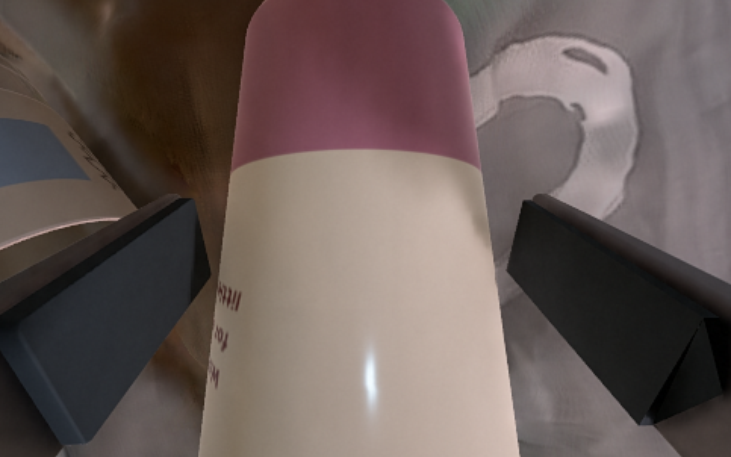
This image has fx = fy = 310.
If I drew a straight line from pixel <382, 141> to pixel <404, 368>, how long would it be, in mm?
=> 40mm.
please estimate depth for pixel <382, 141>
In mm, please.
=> 57mm.
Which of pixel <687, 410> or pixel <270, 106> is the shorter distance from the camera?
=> Pixel <687, 410>.
